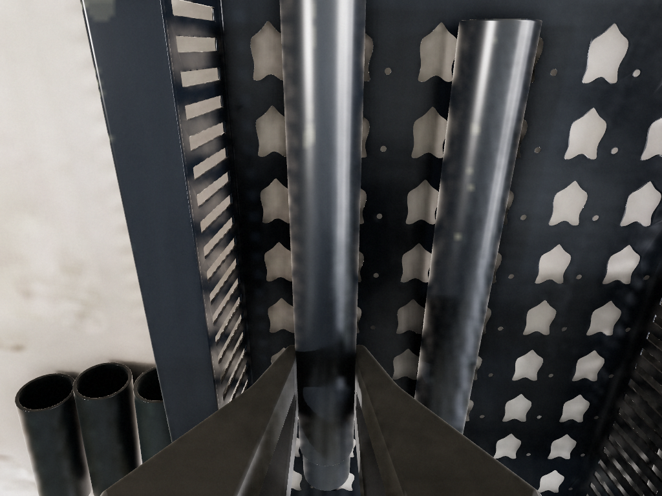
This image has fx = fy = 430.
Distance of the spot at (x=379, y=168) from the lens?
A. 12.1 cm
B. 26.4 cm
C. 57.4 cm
A
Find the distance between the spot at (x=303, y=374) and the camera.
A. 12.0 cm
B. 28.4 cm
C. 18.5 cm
A
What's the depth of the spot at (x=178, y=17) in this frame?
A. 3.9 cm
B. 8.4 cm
B
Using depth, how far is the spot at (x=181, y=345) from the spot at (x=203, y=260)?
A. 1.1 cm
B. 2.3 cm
B
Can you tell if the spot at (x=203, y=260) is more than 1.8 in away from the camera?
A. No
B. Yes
B
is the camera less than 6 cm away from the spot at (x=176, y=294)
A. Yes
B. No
B
